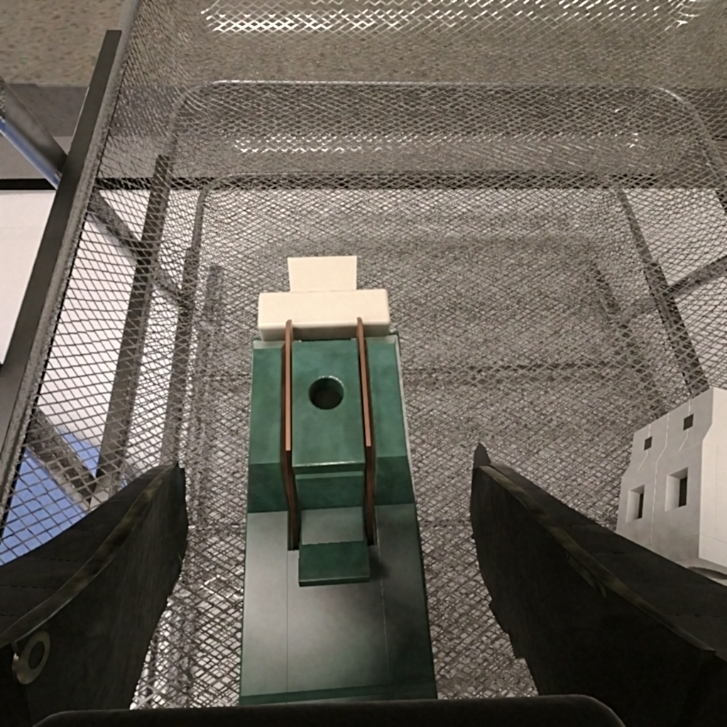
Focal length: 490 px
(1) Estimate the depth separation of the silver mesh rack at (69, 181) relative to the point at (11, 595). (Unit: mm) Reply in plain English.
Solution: It's 74mm farther away.
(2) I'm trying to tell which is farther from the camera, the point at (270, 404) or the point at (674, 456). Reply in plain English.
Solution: It would be the point at (674, 456).
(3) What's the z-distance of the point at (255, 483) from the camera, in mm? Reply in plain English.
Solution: Around 99mm.
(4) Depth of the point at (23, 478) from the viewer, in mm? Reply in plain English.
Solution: Approximately 286mm.
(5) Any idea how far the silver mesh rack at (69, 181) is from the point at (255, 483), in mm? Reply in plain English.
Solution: My estimate is 108mm.
